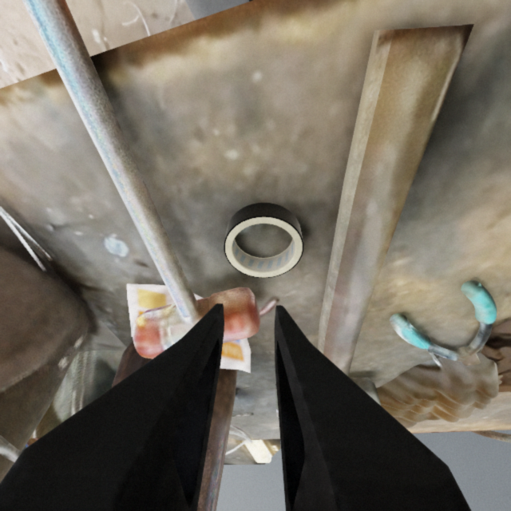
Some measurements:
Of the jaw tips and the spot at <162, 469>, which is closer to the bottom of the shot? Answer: The spot at <162, 469> is closer to the bottom edge than the jaw tips.
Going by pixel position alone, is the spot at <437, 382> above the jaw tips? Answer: No.
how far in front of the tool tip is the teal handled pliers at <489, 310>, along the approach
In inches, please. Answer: Looks like 2.3 inches.
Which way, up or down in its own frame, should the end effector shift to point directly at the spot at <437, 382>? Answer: Shift down.
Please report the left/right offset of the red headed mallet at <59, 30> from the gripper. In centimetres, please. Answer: Roughly 6.8 centimetres left.
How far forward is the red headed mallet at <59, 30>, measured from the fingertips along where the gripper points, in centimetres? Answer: 3.1 centimetres along the approach axis.
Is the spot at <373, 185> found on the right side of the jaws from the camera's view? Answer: yes
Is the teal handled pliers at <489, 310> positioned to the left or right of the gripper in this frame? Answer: I'd say right.
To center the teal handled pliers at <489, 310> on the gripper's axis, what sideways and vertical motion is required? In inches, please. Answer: It's 6.7 inches right and 1.8 inches down.
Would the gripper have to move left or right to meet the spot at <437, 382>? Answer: From what I can see, right.
